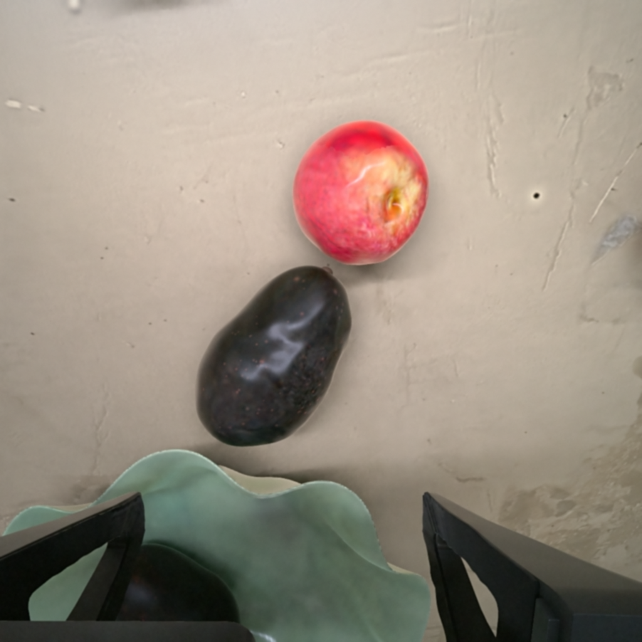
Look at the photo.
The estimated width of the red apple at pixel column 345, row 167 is 5 cm.
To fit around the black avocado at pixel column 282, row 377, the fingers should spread 5 cm.
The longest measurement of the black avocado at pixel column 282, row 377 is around 8 cm.
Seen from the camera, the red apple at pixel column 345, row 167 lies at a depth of 16 cm.
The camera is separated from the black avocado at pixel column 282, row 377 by 18 cm.
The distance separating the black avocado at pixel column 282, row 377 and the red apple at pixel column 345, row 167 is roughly 8 cm.
